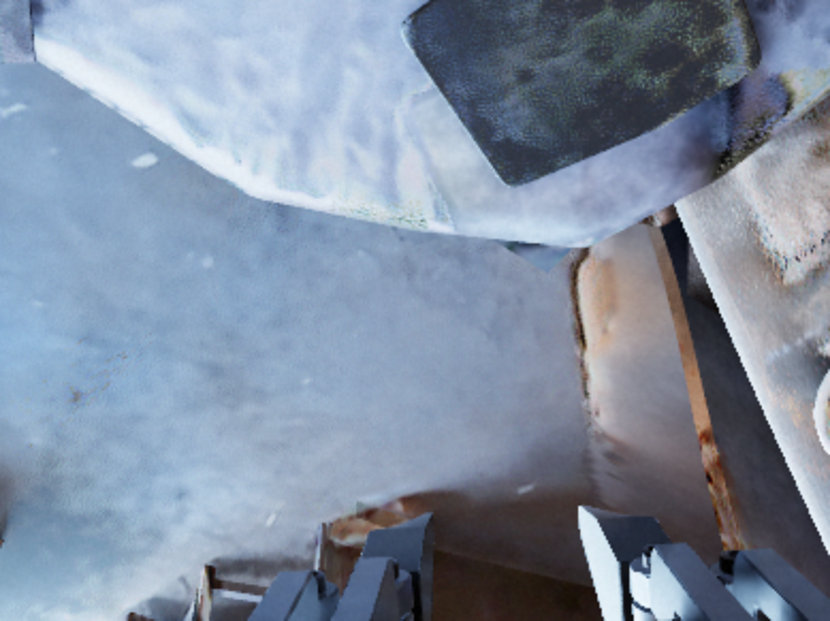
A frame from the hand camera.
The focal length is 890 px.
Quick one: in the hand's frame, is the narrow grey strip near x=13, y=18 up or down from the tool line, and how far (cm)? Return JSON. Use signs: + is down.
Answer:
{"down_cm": -17.7}
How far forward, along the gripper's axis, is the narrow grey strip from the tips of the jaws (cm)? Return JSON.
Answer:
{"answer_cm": 18.3}
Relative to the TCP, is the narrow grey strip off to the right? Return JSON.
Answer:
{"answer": false}
